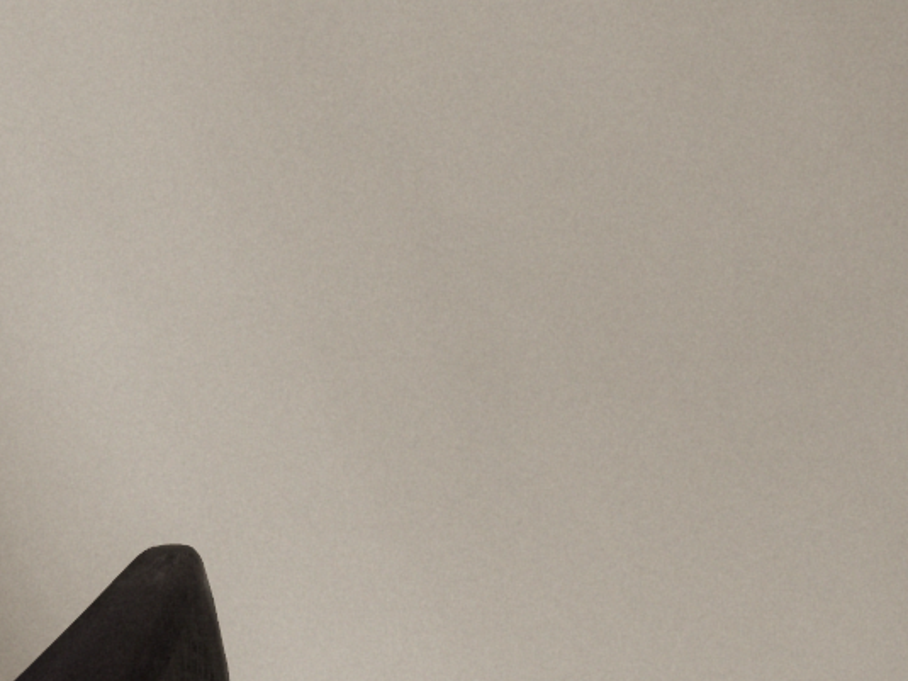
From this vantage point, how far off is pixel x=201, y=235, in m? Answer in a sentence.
Its depth is about 0.186 m.

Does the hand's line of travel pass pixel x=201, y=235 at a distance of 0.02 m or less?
no

